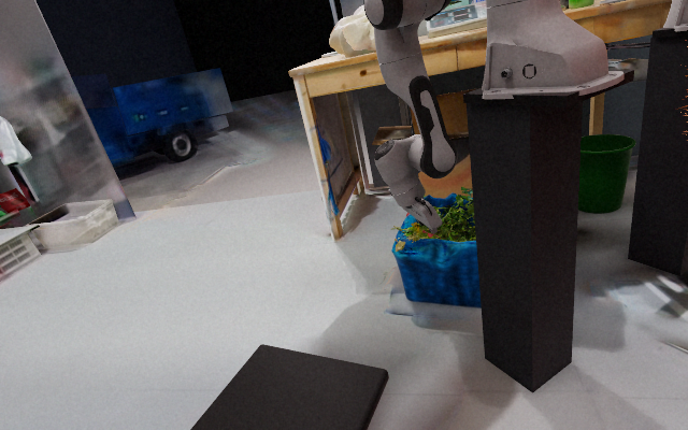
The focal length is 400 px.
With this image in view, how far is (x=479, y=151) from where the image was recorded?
0.780 m

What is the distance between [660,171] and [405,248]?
72.8cm

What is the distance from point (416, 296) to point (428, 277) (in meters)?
0.092

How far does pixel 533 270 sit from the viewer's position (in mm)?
781

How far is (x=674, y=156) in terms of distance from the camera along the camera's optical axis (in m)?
1.058

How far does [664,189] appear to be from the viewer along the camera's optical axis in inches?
43.59

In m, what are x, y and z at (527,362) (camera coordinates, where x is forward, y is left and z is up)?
(0.890, -0.409, -0.330)

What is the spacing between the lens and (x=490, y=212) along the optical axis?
32.12 inches

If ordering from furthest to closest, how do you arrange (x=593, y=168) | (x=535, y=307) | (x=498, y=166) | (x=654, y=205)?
1. (x=593, y=168)
2. (x=654, y=205)
3. (x=535, y=307)
4. (x=498, y=166)

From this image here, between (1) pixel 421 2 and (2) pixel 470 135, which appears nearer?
(2) pixel 470 135

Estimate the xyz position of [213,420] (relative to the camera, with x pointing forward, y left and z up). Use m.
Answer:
(0.686, 0.225, -0.354)

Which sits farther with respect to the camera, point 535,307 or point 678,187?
point 678,187

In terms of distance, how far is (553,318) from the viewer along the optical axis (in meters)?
0.867

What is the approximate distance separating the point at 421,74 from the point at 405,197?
0.323 m

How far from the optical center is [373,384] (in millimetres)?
688

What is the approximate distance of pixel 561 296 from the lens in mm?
859

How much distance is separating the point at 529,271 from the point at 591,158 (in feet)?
3.052

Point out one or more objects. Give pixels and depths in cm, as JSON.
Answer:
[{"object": "blue plastic basket", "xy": [428, 282], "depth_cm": 122.9}, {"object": "wooden desk", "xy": [333, 82], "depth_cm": 148.6}]
